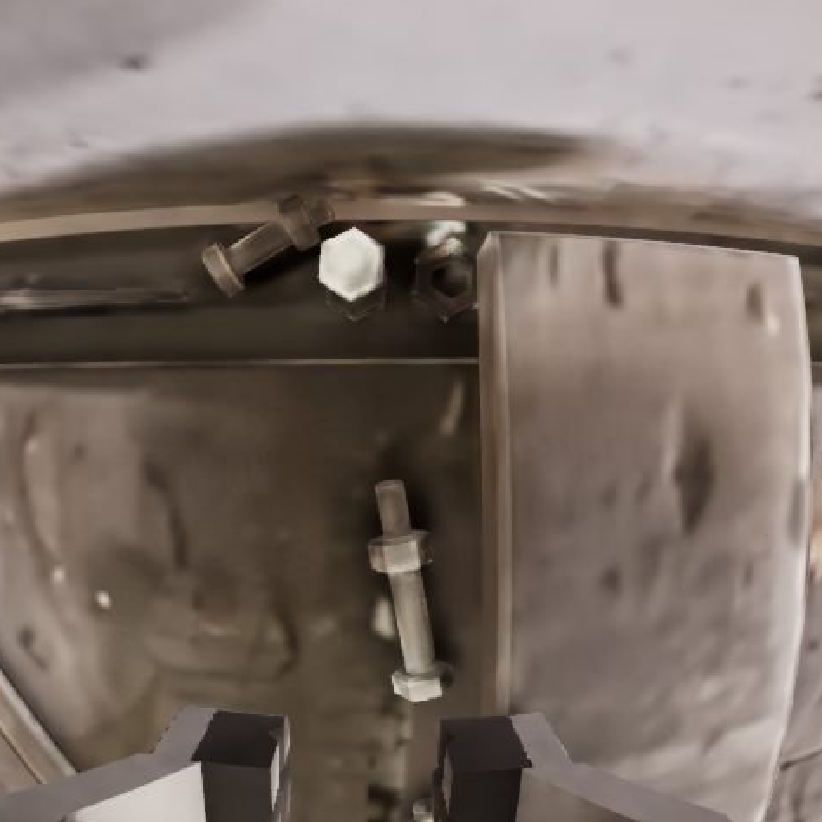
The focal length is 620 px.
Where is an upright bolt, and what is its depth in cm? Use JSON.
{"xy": [345, 274], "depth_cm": 12.4}
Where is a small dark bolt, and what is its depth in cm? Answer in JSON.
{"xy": [302, 233], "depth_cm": 14.1}
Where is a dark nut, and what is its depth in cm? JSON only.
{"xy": [465, 264], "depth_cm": 14.2}
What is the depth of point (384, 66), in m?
0.098
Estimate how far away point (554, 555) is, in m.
0.101
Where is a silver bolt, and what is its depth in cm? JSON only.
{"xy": [396, 554], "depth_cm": 11.3}
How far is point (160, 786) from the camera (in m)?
0.054
